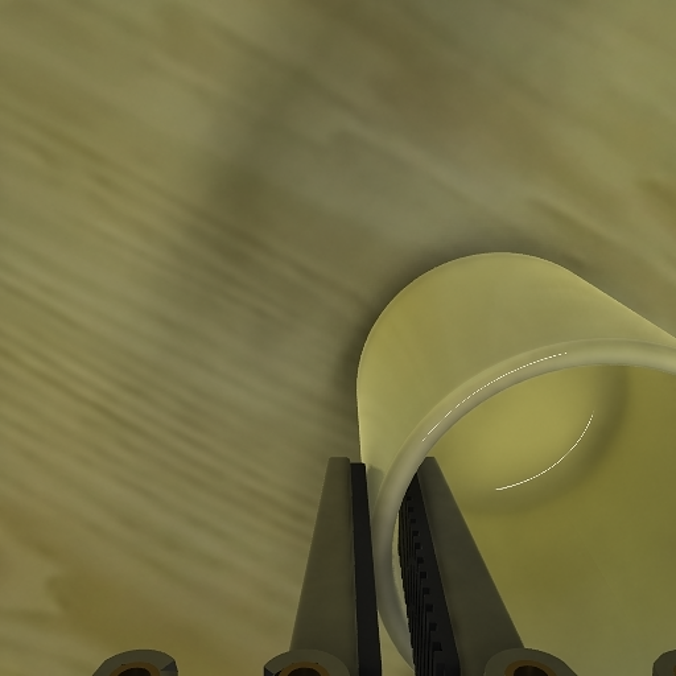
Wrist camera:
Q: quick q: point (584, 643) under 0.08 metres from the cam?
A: no
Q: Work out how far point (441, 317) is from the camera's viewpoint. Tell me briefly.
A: Around 0.173 metres.
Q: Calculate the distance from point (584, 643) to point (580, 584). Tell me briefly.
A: The distance is about 0.021 metres.
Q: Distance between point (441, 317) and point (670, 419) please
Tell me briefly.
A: My estimate is 0.064 metres.
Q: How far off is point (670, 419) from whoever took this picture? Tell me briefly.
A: The depth is 0.188 metres.
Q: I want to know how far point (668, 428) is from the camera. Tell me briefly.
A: The camera is 0.190 metres from point (668, 428).
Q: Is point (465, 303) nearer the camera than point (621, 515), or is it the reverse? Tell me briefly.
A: It's point (465, 303).
